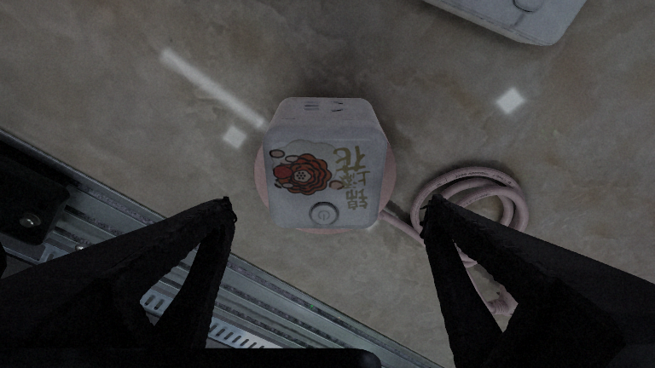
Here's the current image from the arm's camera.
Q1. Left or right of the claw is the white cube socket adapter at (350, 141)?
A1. From what I can see, right.

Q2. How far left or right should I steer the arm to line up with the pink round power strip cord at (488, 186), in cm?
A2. Should be 13.0 centimeters right.

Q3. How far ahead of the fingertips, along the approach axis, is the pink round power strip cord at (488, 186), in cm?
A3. Still 10.3 centimeters.

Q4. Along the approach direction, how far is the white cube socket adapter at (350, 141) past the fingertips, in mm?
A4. 25 millimeters.

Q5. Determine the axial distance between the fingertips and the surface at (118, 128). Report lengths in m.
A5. Approx. 0.113 meters.

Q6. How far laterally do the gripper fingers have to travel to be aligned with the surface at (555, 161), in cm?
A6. Just about 18.2 centimeters right.

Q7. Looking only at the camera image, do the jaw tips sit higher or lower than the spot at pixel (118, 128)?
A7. In the camera image, the jaw tips appear lower than the spot at pixel (118, 128).

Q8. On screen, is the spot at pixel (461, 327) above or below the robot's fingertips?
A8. In the picture, the spot at pixel (461, 327) is below the robot's fingertips.

